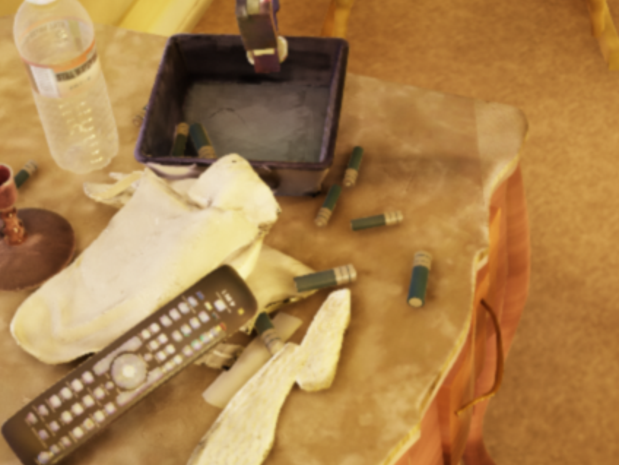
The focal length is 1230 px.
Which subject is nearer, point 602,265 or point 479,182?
point 479,182

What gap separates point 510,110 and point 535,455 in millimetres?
578

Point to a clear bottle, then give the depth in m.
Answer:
(56, 37), 0.997 m

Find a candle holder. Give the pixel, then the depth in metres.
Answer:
[45, 237], 1.047 metres

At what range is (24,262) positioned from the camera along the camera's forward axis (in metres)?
1.03

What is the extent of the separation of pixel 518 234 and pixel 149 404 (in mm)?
429

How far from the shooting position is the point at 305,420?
0.92 metres

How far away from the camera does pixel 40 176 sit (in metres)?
1.12

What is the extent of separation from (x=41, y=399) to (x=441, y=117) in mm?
455

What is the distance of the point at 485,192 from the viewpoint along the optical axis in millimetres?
1068

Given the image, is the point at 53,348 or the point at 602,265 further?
the point at 602,265

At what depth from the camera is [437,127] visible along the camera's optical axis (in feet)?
3.69

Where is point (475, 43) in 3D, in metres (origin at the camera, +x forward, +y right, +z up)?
(2.096, 0.283, 0.322)

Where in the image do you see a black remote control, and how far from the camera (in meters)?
[88, 413], 0.903 meters

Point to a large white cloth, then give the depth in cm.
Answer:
(165,252), 94.8 cm

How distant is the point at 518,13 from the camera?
7.026 feet

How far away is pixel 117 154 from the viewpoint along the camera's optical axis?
1131 millimetres

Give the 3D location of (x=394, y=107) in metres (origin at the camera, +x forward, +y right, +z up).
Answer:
(1.148, 0.080, 0.116)

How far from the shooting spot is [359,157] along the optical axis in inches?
43.10

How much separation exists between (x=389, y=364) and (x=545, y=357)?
0.74m
